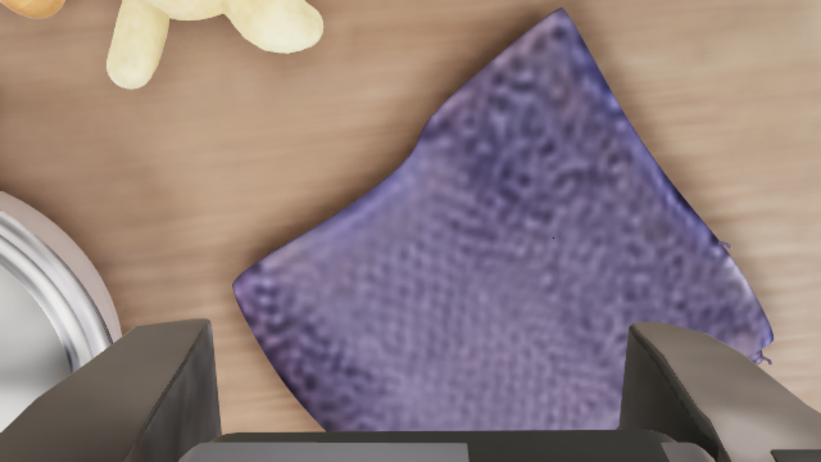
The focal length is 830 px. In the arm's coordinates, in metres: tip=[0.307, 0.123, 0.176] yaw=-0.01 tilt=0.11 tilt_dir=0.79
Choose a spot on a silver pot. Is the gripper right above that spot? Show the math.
Silver pot: at (103, 327)
Going straight down, the gripper lands at: (390, 225)
Offset right in the picture ≈ -0.063 m
Offset up in the picture ≈ -0.016 m
Picture right, in the arm's axes = (cos(yaw), sin(yaw)) = (cos(-0.01), sin(-0.01)) = (1.000, -0.010)
Picture up, in the arm's axes = (-sin(yaw), cos(yaw)) = (0.010, 1.000)
Move = offset right × picture right + offset up × picture up = -0.063 × (1.000, -0.010) + (-0.016) × (0.010, 1.000) = (-0.063, -0.015) m
Goal = tip + move = (0.307, 0.123) + (-0.063, -0.015) = (0.244, 0.108) m
Length of the move = √((-0.063)² + (-0.015)²) = 0.065 m
Lined up (within 0.02 m)? 0.065 ≥ 0.02, so no
